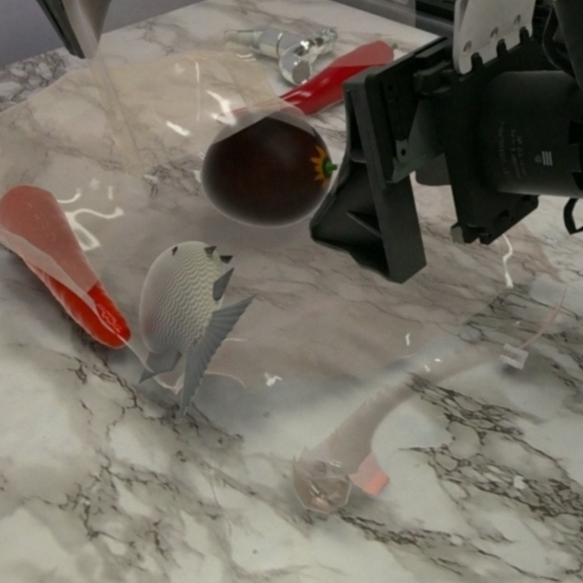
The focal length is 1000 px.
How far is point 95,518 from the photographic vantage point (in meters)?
0.464

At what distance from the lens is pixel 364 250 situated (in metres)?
0.515

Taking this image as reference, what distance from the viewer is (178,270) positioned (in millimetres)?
515

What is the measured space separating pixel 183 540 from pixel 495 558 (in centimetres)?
13.8

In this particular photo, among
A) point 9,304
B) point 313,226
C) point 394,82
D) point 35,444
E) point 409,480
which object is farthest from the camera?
point 9,304

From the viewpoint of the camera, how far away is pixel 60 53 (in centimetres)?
93.6

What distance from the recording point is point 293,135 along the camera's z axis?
61.7 centimetres

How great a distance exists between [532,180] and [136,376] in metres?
0.235

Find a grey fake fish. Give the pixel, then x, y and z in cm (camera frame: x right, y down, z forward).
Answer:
(181,320), at (-5.2, 1.4, 48.0)

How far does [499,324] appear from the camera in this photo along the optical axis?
571 millimetres

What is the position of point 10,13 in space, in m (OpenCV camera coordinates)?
(-0.263, -0.261, 0.942)

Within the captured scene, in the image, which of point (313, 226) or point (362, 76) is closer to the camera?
point (362, 76)

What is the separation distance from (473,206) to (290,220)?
0.184 meters

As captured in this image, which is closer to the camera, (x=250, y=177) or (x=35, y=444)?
(x=35, y=444)

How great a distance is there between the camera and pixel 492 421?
506 millimetres

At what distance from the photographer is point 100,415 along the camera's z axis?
522mm

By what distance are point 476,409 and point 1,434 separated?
24.3cm

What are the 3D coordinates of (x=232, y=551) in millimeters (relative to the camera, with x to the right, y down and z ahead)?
(-26, 115, 445)
